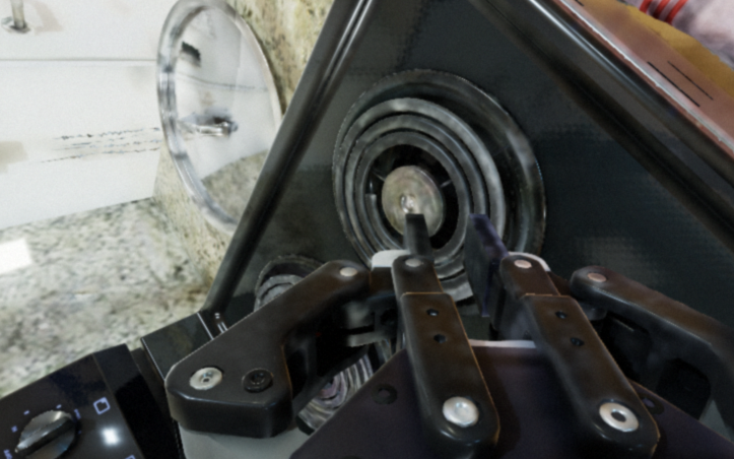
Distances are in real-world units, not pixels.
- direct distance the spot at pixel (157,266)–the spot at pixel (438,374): 76 cm.
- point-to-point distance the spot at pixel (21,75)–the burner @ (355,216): 90 cm.
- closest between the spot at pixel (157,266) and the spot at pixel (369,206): The spot at pixel (369,206).
